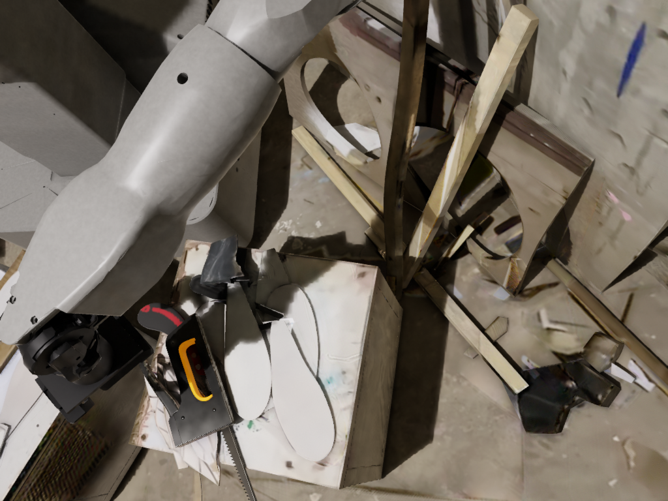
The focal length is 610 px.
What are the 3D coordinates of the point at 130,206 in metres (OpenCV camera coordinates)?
(-0.177, -0.038, 0.531)

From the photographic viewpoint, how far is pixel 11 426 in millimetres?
924

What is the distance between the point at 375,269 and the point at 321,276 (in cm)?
8.0

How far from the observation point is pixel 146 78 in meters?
1.127

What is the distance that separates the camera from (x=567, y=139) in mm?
804

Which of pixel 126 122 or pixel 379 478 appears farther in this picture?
pixel 379 478

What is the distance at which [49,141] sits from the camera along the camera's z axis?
102.1 cm

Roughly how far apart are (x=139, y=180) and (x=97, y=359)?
209mm

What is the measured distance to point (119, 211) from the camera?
1.740 feet

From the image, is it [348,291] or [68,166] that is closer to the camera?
[348,291]

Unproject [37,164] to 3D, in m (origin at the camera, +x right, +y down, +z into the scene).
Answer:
(-0.572, -0.166, 1.178)

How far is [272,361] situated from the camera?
2.836 ft

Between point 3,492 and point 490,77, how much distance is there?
35.31 inches

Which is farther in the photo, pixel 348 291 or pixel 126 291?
pixel 348 291

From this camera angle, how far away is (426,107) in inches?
37.43

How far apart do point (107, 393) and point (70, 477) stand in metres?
0.156

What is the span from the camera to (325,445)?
821 mm
